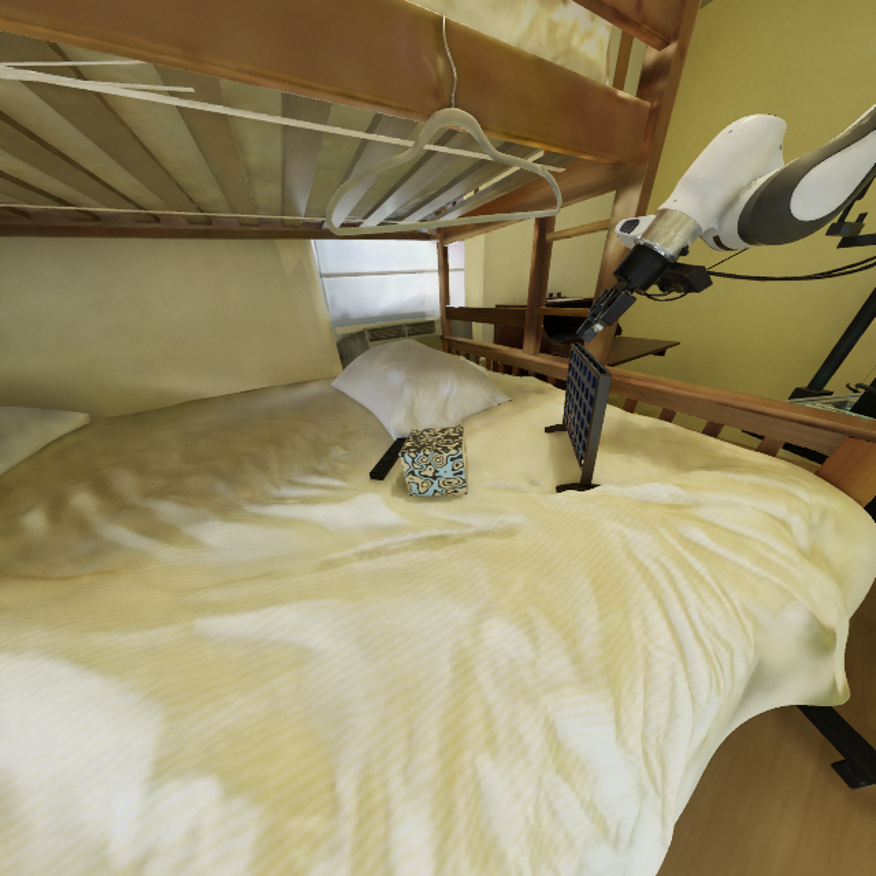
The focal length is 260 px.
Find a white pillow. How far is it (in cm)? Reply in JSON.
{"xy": [385, 371], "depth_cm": 86.9}
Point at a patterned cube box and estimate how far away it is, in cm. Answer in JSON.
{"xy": [435, 471], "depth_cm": 51.9}
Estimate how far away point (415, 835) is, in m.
0.199
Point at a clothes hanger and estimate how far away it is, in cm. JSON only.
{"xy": [445, 117], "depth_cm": 39.7}
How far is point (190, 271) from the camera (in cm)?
106.9
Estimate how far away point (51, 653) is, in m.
0.285
